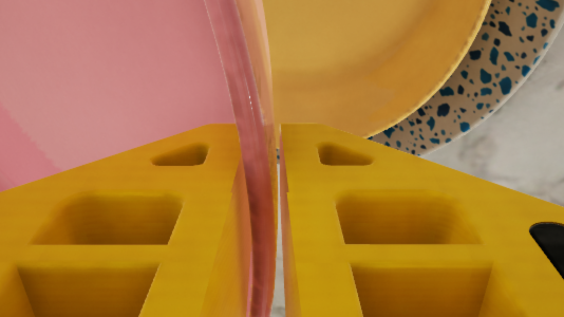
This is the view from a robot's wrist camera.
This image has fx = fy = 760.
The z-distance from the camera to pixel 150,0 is 4 in.
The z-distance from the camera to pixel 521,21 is 9 in.
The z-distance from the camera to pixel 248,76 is 3 in.
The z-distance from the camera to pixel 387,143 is 11 in.
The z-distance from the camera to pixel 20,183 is 8 in.
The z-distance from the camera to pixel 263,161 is 3 in.
